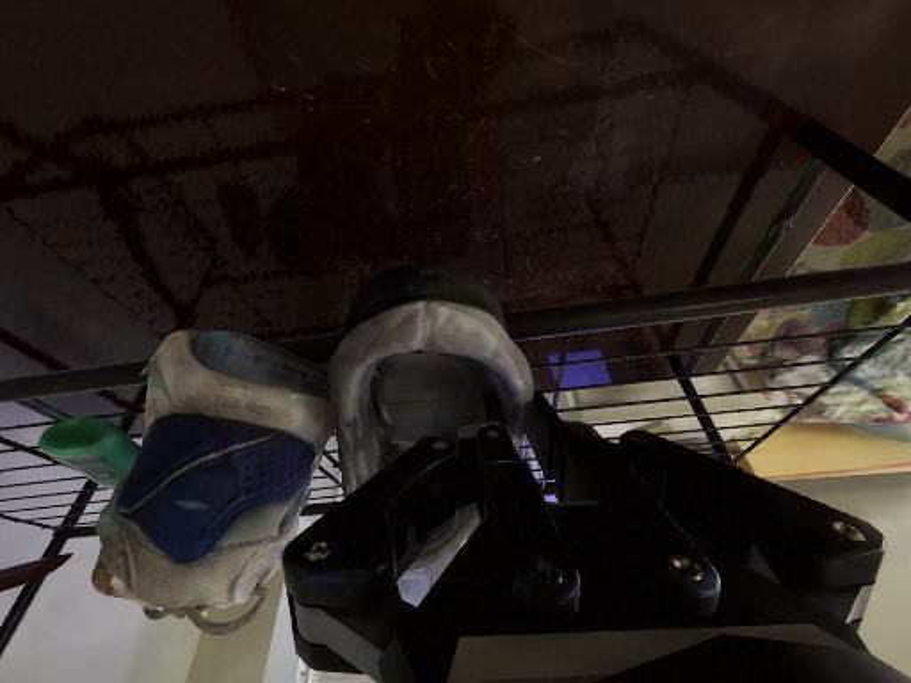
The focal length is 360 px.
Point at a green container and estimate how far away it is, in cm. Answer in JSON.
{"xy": [98, 441], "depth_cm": 23.3}
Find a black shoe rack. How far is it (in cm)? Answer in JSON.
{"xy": [593, 313], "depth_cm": 17.8}
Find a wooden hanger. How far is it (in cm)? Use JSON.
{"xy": [16, 571], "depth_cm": 38.0}
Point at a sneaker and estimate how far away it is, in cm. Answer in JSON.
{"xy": [255, 445], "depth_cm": 14.2}
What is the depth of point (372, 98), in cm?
23.0
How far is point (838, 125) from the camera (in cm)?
25.6
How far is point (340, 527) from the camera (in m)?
0.082
